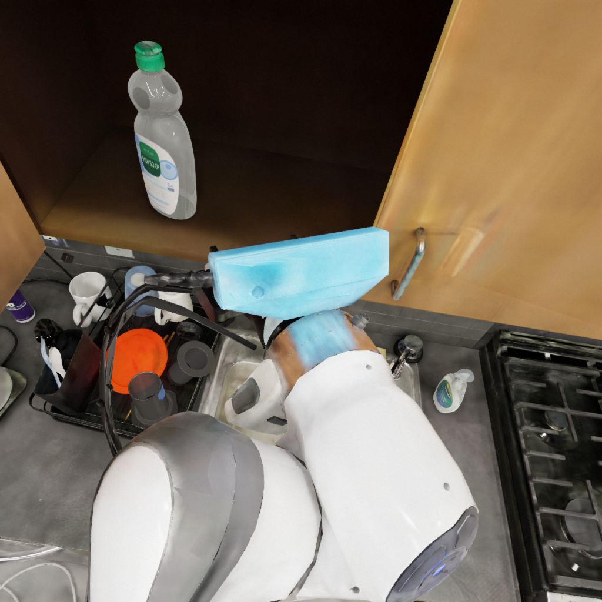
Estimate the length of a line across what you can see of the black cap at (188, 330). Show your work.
True span ≈ 6.4 cm
Endpoints: (176, 328), (202, 334)
Apparent span = √((202 − 176)² + (334 − 328)²) = 27 px
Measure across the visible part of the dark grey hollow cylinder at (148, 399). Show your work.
True span ≈ 9.6 cm
Endpoints: (131, 402), (175, 396)
Apparent span = √((175 − 131)² + (402 − 396)²) = 44 px
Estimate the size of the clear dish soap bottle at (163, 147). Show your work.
True span ≈ 19.6 cm
Endpoints: (149, 71), (178, 219)
Apparent span = √((178 − 149)² + (219 − 71)²) = 151 px
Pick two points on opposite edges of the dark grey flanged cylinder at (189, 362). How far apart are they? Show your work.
True span ≈ 7.4 cm
Endpoints: (182, 345), (195, 377)
Apparent span = √((195 − 182)² + (377 − 345)²) = 35 px
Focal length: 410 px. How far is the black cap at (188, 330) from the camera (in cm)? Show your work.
Depth = focal length × true span / apparent span = 410 × 6.4 / 27 = 97.2 cm
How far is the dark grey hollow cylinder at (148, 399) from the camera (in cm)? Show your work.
Depth = focal length × true span / apparent span = 410 × 9.6 / 44 = 89.5 cm
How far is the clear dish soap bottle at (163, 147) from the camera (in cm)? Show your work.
Depth = focal length × true span / apparent span = 410 × 19.6 / 151 = 53.2 cm
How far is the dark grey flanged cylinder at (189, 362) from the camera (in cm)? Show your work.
Depth = focal length × true span / apparent span = 410 × 7.4 / 35 = 86.7 cm
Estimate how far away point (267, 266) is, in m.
0.275
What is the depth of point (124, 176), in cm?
65.5
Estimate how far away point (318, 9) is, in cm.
56.2
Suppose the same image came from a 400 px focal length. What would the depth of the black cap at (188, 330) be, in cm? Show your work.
Depth = focal length × true span / apparent span = 400 × 6.4 / 27 = 94.8 cm
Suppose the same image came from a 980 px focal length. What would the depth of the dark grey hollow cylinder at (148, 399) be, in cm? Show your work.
Depth = focal length × true span / apparent span = 980 × 9.6 / 44 = 213.8 cm
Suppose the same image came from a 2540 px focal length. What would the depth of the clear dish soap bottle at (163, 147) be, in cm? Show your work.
Depth = focal length × true span / apparent span = 2540 × 19.6 / 151 = 329.7 cm
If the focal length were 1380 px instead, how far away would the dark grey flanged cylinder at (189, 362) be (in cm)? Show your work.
Depth = focal length × true span / apparent span = 1380 × 7.4 / 35 = 291.8 cm
